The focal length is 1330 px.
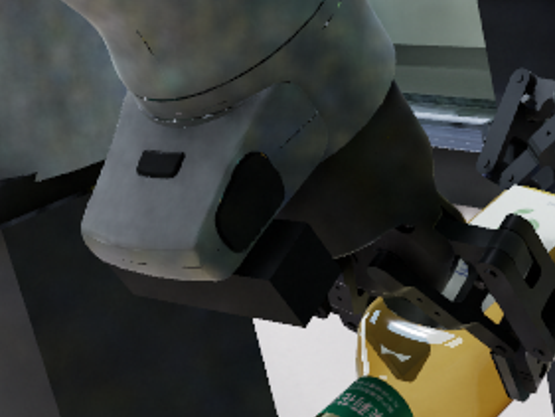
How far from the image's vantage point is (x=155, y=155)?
1.483 ft

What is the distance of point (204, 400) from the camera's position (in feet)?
2.705

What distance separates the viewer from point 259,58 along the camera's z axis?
0.430 meters

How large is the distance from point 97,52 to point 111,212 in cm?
32.8

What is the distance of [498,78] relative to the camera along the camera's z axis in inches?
43.86

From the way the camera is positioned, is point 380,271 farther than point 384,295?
No

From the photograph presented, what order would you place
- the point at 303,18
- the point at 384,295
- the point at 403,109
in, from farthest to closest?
the point at 384,295
the point at 403,109
the point at 303,18

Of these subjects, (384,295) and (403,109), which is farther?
(384,295)

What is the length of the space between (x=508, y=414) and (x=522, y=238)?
1261mm

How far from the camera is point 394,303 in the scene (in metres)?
0.557

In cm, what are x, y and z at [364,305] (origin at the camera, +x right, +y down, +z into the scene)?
(3.7, 4.1, 57.1)

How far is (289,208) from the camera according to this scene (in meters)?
0.478

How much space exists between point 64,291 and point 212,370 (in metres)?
0.118

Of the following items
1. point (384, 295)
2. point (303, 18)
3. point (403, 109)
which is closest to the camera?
point (303, 18)

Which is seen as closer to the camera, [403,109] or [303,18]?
[303,18]

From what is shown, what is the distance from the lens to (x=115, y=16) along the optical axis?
1.394 feet

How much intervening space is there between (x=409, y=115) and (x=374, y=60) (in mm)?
40

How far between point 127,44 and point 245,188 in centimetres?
6.1

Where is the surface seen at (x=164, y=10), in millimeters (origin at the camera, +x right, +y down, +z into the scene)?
(-35, -62, 419)

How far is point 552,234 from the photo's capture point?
0.585m

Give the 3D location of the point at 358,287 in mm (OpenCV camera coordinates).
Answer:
(34, 33, 557)

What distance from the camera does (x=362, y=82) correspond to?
45.5 cm

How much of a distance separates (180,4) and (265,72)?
36 mm
